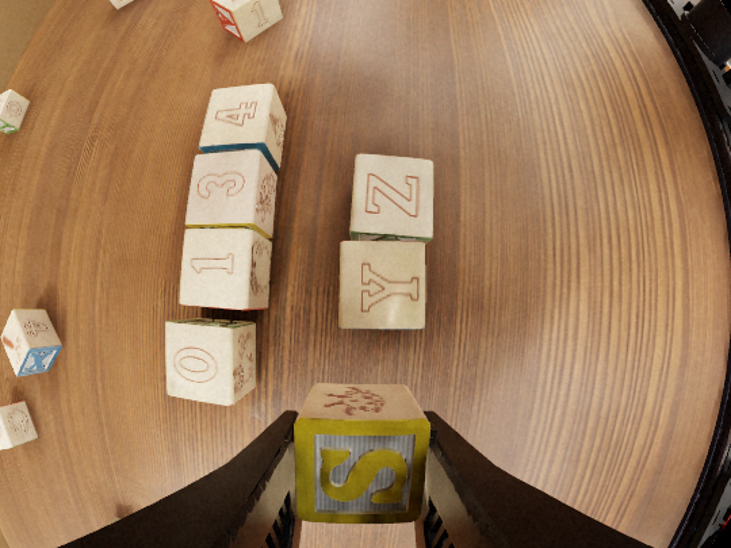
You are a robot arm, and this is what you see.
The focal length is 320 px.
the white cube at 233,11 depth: 121 millimeters
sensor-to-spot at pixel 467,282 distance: 140 millimeters
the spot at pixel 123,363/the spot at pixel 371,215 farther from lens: the spot at pixel 123,363
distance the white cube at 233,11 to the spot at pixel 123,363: 201 millimeters
